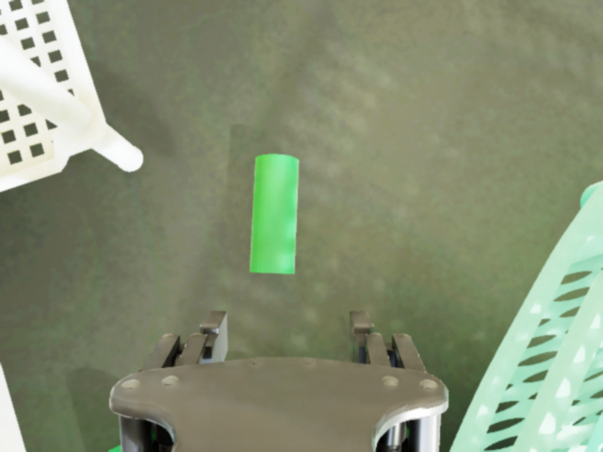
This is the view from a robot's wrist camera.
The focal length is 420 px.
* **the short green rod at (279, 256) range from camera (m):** 0.275
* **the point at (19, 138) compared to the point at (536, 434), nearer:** point at (536, 434)
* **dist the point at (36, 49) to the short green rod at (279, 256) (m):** 0.205
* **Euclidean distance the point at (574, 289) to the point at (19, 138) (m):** 0.392
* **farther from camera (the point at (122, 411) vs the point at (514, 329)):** point at (514, 329)
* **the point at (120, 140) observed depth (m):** 0.268
